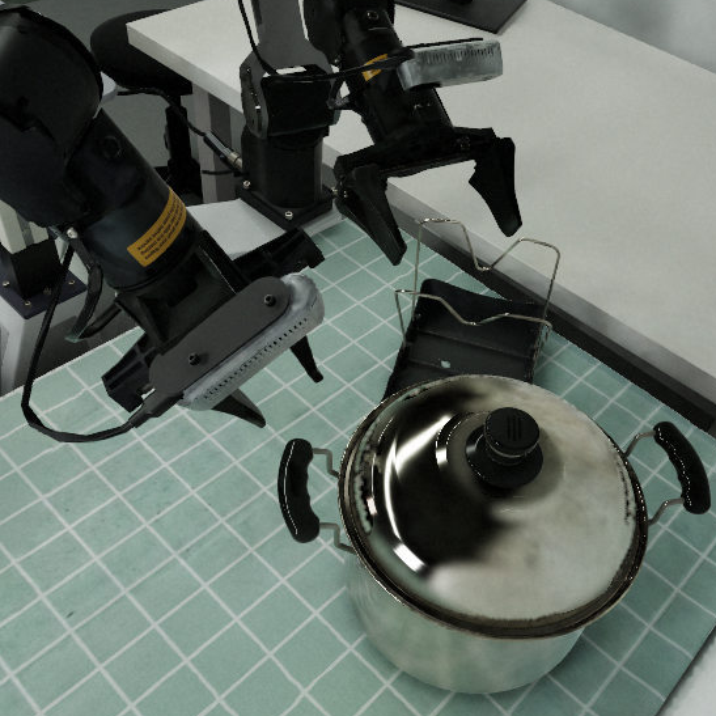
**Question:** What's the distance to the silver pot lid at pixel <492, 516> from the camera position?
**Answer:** 20 inches

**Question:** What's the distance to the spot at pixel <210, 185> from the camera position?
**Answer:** 59 inches

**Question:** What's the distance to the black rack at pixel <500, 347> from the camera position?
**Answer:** 33 inches

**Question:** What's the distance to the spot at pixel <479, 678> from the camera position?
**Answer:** 22 inches

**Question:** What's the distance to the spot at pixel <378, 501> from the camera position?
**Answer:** 20 inches

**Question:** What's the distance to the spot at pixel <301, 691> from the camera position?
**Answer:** 23 inches

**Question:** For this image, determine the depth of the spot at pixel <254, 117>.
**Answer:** 33 inches

